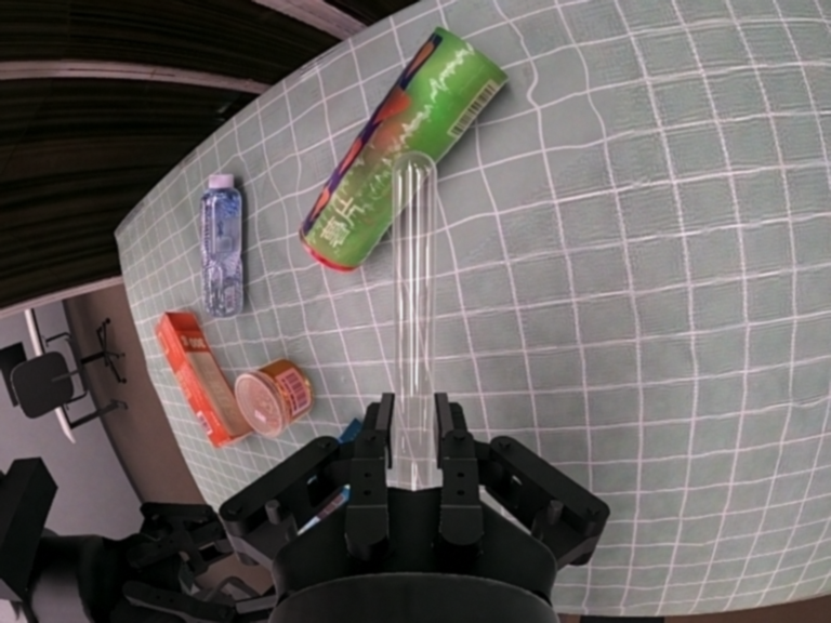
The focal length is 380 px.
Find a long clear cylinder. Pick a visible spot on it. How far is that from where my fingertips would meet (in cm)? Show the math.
Where the fingertips would meet: pixel (414, 415), depth ≈ 19.0 cm
Long clear cylinder: pixel (416, 221), depth ≈ 15.3 cm
Ahead = object depth - fingertip depth = 15.3 - 19.0 = -3.7 cm
Right of the fingertips ≈ 0.1 cm
Down from the fingertips ≈ -8.9 cm
Distance = √(ahead² + right² + down²) = √((-3.7)² + 0.1² + (-8.9)²) = 9.6 cm
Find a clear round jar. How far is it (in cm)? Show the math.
Position in the image: (298, 382)
Edge pixels: (273, 360), (304, 415)
Span in the image = √((304 - 273)² + (415 - 360)²) = 63 px
Actual span ≈ 7.6 cm
Distance = focal length · actual span / span in the image = 380 · 7.6 / 63 = 45.8 cm
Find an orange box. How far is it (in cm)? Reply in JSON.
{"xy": [226, 414], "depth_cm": 51.6}
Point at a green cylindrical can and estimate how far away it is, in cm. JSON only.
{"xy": [444, 95], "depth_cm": 22.8}
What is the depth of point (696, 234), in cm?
22.5
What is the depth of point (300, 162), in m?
0.368
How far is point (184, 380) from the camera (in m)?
0.533
